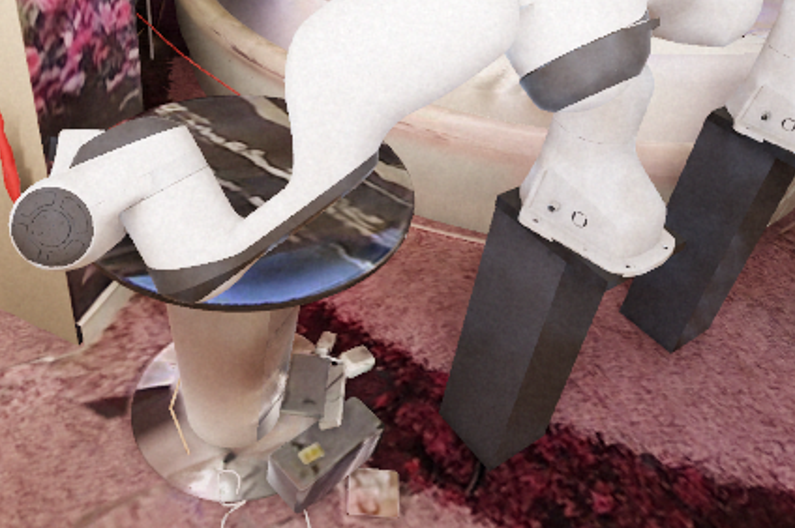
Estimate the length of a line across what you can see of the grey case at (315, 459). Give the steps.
Real size ≈ 20.8 cm
Edge pixels: (275, 491), (374, 414)
Size in pixels = √((374 − 275)² + (491 − 414)²) = 125 px
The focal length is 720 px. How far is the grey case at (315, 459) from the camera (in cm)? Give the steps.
Depth = focal length × real size / size in pixels = 720 × 20.8 / 125 = 119.8 cm
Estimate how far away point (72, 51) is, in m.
1.147
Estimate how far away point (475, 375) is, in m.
1.240
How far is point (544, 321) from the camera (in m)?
1.057
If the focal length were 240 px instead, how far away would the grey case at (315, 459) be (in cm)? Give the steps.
Depth = focal length × real size / size in pixels = 240 × 20.8 / 125 = 39.9 cm
